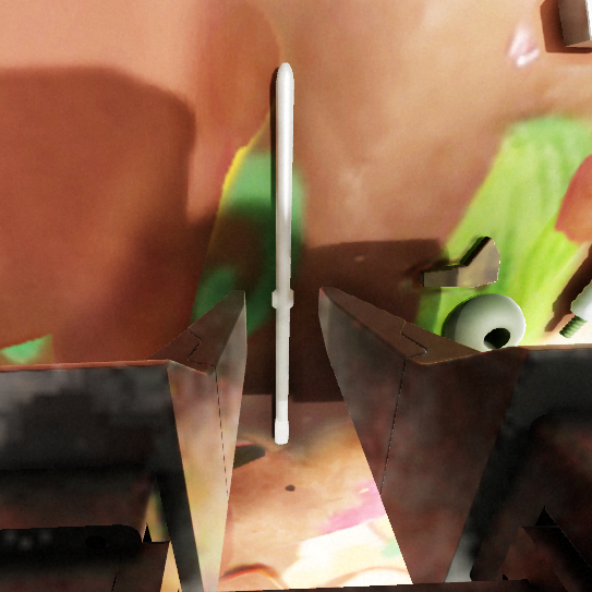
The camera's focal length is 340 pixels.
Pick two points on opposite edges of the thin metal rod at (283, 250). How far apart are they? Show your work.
True size ≈ 13.1 cm
Edges: (282, 443), (284, 63)
Size in pixels = √((284 - 282)² + (443 - 63)²) = 380 px
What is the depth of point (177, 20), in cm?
8.4
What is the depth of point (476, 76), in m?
0.090
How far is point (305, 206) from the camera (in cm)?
10.4
